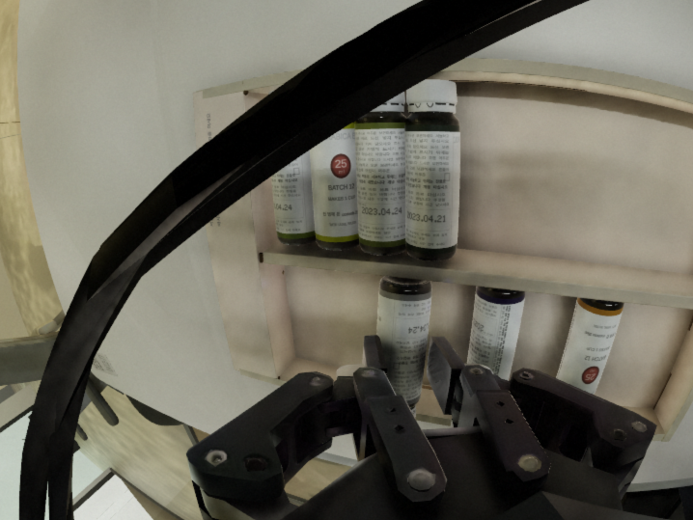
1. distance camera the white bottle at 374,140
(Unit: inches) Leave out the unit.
5.7
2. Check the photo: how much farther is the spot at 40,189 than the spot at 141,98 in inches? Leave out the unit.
4.6
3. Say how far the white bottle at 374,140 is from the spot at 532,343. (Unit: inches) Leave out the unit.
5.2
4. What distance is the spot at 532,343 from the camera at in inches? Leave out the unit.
6.8
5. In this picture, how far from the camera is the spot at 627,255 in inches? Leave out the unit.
5.5
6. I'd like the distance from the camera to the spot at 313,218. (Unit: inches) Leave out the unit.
7.0
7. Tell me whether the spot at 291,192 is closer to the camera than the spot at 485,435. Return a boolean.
false
